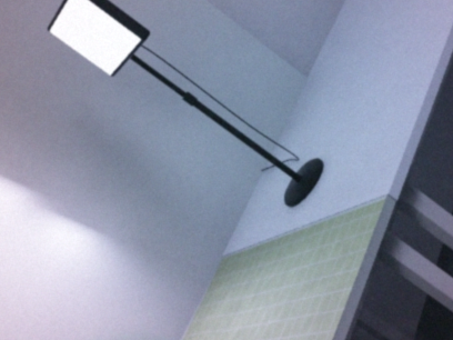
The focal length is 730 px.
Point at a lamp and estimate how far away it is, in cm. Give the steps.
Position in the image: (99, 16)
Opposite edges: (62, 3), (311, 190)
Apparent span = sqrt((311 - 62)**2 + (190 - 3)**2) = 311 px
True span ~ 75.6 cm
Depth = focal length * true span / apparent span = 730 * 75.6 / 311 = 177.5 cm
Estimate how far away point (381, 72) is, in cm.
193.0
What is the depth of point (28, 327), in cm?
178.6
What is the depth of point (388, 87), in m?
1.827
